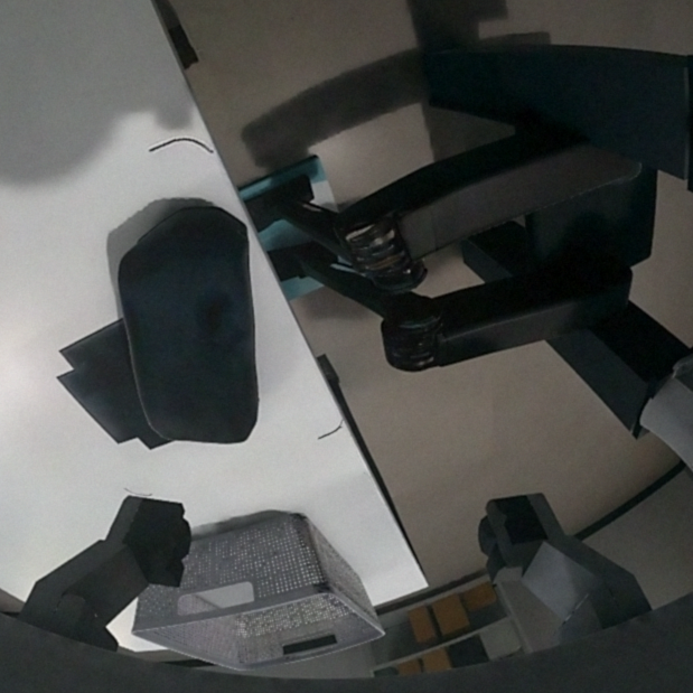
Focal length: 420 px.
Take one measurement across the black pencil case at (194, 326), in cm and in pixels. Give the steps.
Physical size: about 9.2 cm
Opposite edges: (126, 331), (255, 322)
Apparent size = sqrt((255 - 126)^2 + (331 - 322)^2) = 129 px
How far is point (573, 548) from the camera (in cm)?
7.3
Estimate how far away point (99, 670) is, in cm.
4.2
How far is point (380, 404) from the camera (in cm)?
151.5
